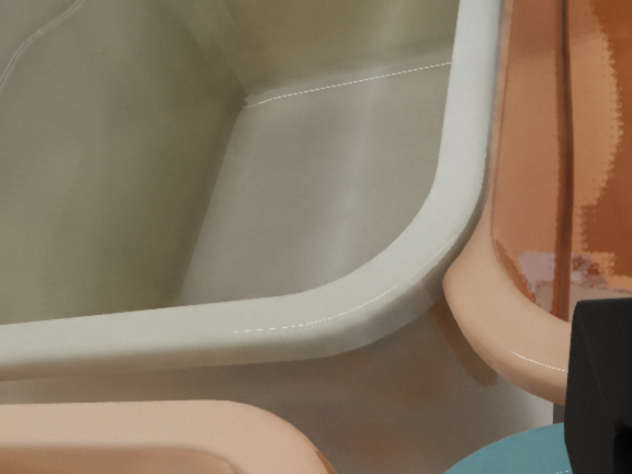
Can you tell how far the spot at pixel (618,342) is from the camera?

75 millimetres

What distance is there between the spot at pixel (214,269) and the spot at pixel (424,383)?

247 millimetres

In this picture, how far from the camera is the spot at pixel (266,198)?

489 millimetres

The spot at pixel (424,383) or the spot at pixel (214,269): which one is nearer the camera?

the spot at pixel (424,383)

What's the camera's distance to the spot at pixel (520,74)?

236 millimetres

